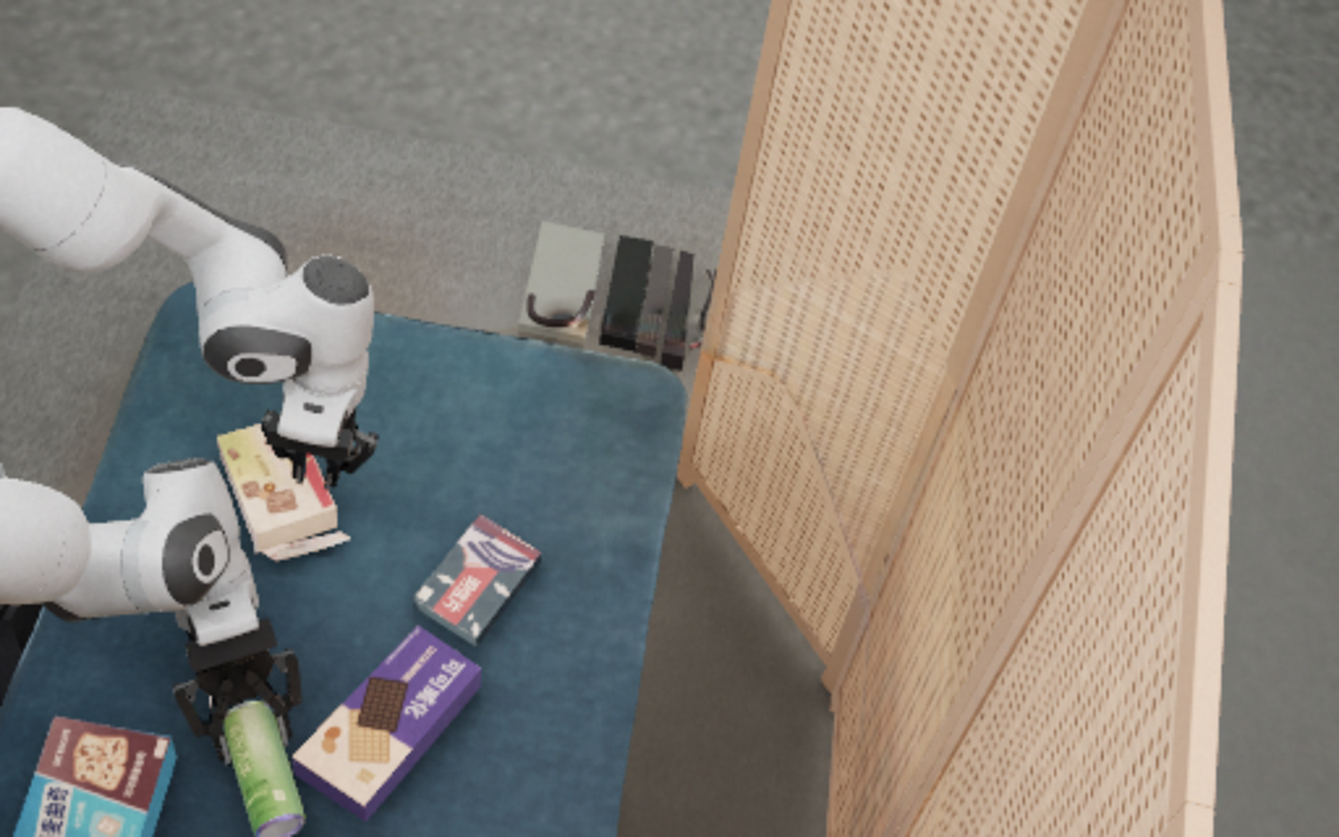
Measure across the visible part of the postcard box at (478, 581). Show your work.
Actual span ≈ 9.7 cm
Opposite edges: (447, 557), (509, 604)
Span in the image = √((509 − 447)² + (604 − 557)²) = 78 px
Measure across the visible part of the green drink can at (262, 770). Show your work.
Actual span ≈ 5.4 cm
Opposite edges: (238, 778), (287, 762)
Span in the image = √((287 − 238)² + (778 − 762)²) = 52 px
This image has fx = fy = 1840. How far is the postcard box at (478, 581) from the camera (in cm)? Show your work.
Depth = focal length × actual span / span in the image = 1840 × 9.7 / 78 = 228.8 cm
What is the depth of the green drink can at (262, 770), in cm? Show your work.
Depth = focal length × actual span / span in the image = 1840 × 5.4 / 52 = 191.1 cm
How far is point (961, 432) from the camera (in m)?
2.273
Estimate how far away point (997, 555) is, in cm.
194.2
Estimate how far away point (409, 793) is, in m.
2.081
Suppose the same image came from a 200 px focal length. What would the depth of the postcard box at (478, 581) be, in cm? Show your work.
Depth = focal length × actual span / span in the image = 200 × 9.7 / 78 = 24.9 cm
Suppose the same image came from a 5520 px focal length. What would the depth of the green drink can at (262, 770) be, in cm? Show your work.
Depth = focal length × actual span / span in the image = 5520 × 5.4 / 52 = 573.2 cm
